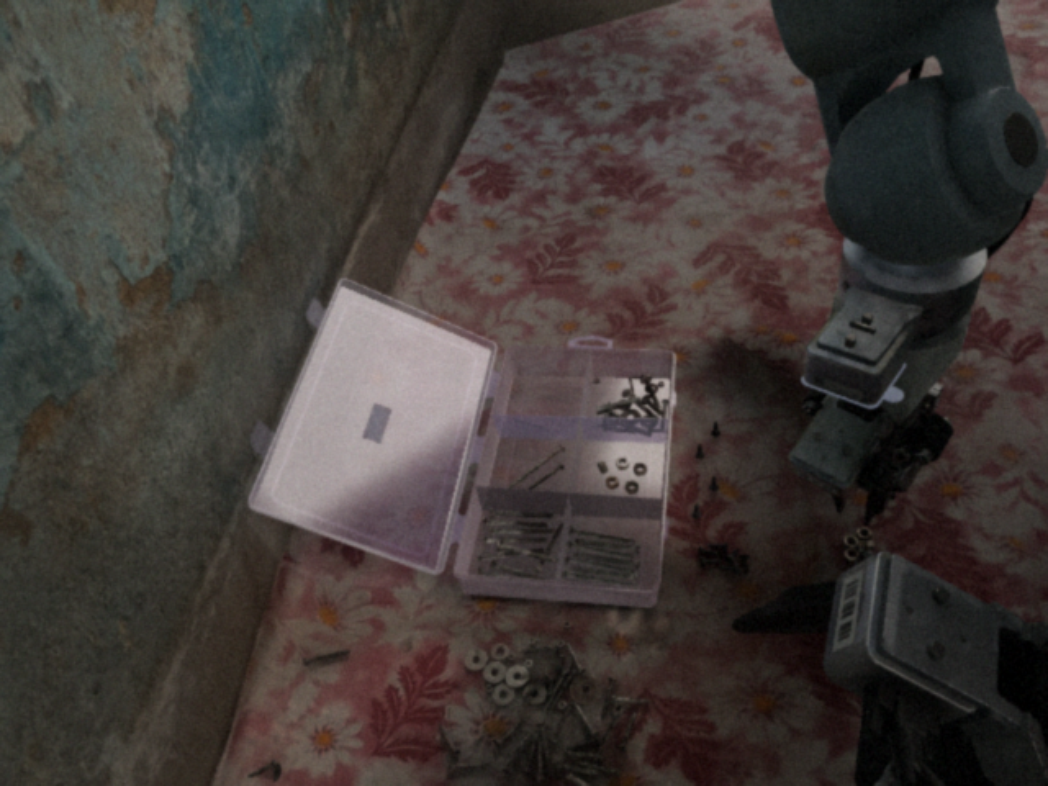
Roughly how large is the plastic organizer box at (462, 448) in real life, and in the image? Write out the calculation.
Actual span ~ 31.7 cm
Opposite edges: (284, 409), (666, 494)
Span in pixels = sqrt((666 - 284)**2 + (494 - 409)**2) = 391 px
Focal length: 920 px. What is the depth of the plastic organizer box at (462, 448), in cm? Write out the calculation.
Distance = focal length * actual span / span in pixels = 920 * 31.7 / 391 = 74.6 cm
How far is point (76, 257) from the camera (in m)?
0.494
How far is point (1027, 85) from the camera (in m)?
1.078
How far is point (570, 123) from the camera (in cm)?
116.4
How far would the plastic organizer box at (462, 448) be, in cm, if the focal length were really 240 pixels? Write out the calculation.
Distance = focal length * actual span / span in pixels = 240 * 31.7 / 391 = 19.5 cm
